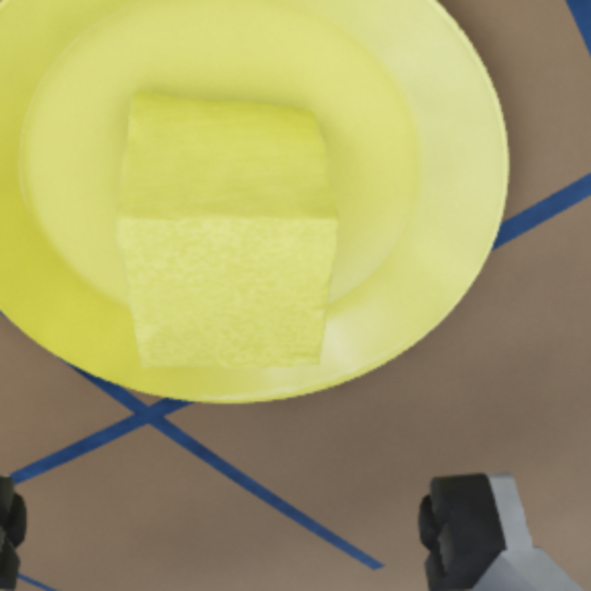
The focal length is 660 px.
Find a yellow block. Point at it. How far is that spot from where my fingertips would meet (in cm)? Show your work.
Where the fingertips would meet: at (220, 492), depth ≈ 11.6 cm
Yellow block: at (259, 243), depth ≈ 15.8 cm
Ahead = object depth - fingertip depth = 15.8 - 11.6 = 4.2 cm
Right of the fingertips ≈ 0.8 cm
Down from the fingertips ≈ -4.8 cm
Total distance = √(ahead² + right² + down²) = √(4.2² + 0.8² + (-4.8)²) = 6.4 cm
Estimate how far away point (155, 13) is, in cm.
18.0
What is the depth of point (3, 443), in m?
0.33
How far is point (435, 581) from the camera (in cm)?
10.5
